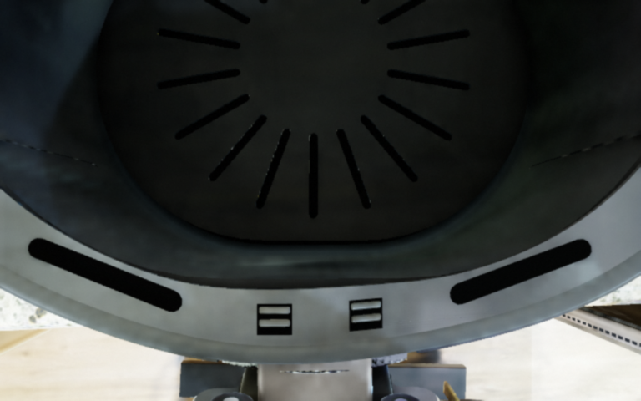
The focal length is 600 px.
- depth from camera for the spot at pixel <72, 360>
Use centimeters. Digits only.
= 140.6
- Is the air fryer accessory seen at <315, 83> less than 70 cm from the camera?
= yes
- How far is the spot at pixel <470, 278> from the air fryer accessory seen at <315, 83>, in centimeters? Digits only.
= 15.2
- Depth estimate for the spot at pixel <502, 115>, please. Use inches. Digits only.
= 11.1
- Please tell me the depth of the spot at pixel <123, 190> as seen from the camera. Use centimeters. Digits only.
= 26.6
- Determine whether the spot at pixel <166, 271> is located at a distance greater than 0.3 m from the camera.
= no
